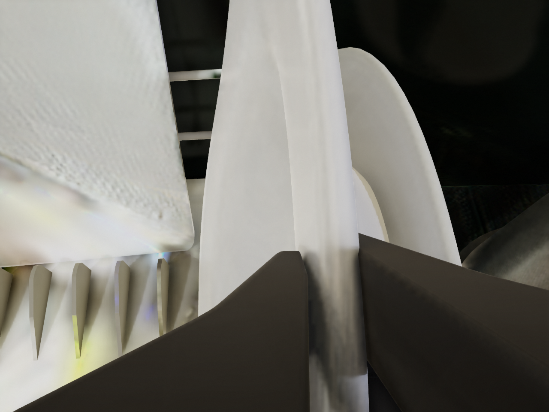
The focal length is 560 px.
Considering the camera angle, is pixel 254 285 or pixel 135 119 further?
pixel 135 119

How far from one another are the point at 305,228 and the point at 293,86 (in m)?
0.03

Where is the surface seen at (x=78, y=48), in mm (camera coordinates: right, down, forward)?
(-91, -73, 260)

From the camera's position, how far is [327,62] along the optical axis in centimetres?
6.4

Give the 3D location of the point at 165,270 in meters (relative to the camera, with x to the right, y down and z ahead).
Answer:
(-0.066, 0.039, 0.338)

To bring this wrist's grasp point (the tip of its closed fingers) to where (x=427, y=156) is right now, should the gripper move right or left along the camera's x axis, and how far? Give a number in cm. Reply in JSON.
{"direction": "right", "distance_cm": 3.0}

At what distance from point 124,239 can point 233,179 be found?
151mm

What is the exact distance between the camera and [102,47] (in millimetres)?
260

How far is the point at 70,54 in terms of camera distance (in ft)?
0.86

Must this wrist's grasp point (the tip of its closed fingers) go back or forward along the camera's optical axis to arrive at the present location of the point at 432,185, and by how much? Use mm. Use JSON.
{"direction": "forward", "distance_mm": 50}

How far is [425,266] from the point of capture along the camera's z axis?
0.04 m

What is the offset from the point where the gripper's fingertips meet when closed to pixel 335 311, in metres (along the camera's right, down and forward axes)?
(0.000, -0.001, -0.026)

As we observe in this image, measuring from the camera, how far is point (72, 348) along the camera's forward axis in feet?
1.07

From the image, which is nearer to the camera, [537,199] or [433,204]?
[433,204]

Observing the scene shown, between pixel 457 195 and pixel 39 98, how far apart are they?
0.31 m

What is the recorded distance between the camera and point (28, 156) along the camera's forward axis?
0.978 feet

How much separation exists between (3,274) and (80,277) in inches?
1.95

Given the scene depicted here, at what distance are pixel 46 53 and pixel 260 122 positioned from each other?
133 millimetres

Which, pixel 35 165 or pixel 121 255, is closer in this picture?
pixel 35 165

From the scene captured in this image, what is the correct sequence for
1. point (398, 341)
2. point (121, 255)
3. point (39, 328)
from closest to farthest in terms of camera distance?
1. point (398, 341)
2. point (39, 328)
3. point (121, 255)

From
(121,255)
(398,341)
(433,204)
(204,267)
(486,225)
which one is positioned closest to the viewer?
(398,341)

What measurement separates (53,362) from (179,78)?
176 millimetres

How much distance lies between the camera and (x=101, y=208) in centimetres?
32.8

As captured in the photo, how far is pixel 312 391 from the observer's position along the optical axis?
0.06 m

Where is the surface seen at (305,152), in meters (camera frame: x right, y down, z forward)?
(0.004, -0.007, 0.072)

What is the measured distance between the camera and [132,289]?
34.5cm

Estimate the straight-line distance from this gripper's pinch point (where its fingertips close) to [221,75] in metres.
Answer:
0.16
